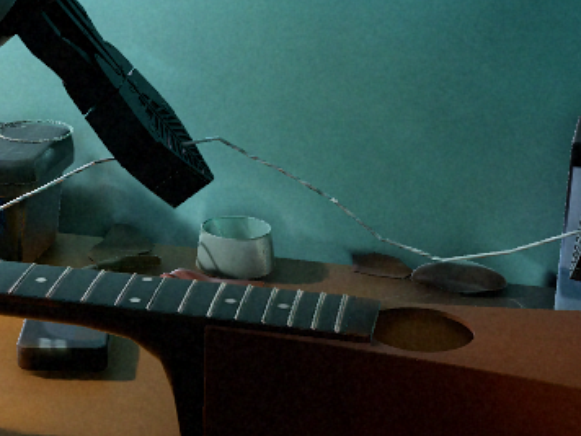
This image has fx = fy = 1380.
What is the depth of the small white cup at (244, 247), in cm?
107.5
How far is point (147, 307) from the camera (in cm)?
78.9
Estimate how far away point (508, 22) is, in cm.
101.1
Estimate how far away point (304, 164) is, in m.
1.096
